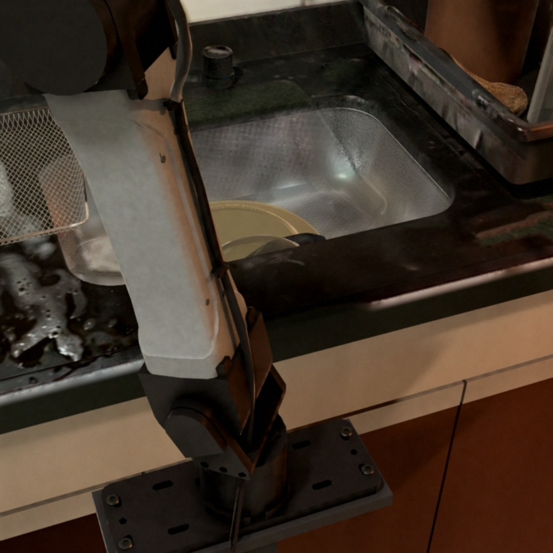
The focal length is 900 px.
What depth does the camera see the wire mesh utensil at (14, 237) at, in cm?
87.6
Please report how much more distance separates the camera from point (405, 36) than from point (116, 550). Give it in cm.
42.0
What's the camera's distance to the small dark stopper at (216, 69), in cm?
113.0
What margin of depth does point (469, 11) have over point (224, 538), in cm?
39.7
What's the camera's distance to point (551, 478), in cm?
124.4
